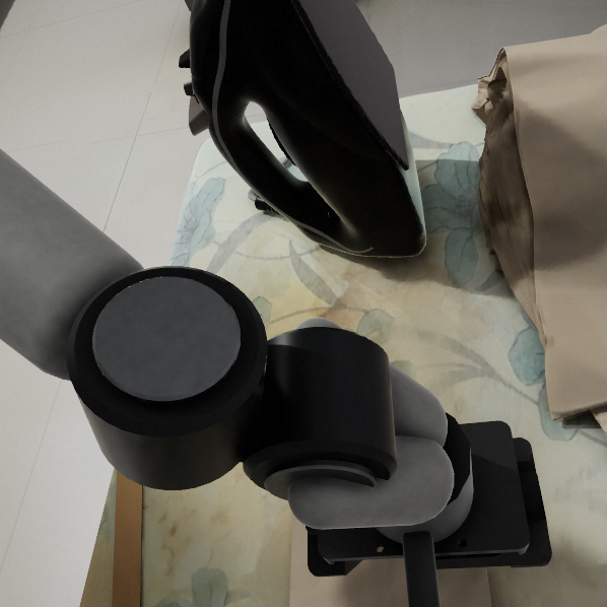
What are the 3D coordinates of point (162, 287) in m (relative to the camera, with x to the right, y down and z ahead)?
(-0.046, -0.005, 0.218)

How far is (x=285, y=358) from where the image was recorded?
0.245m

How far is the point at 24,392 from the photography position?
1882 millimetres

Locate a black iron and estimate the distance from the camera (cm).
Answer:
[291, 42], 41.4 cm

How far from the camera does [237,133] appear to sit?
1.698 feet

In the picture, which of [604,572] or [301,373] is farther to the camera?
[604,572]

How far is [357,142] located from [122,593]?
0.378m

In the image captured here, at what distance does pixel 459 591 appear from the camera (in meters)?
0.410

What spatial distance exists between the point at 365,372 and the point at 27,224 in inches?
5.16

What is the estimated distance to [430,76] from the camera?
6.758 ft

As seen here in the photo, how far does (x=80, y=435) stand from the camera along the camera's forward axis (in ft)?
5.696

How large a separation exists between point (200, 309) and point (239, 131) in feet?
1.088

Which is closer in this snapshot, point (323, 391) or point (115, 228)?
point (323, 391)

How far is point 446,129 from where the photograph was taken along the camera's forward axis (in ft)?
2.160

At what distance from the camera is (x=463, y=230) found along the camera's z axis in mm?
586

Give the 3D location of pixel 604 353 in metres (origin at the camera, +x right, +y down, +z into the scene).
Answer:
(0.204, 0.034, 0.451)

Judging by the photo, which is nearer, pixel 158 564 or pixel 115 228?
pixel 158 564

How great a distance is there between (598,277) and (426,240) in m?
0.162
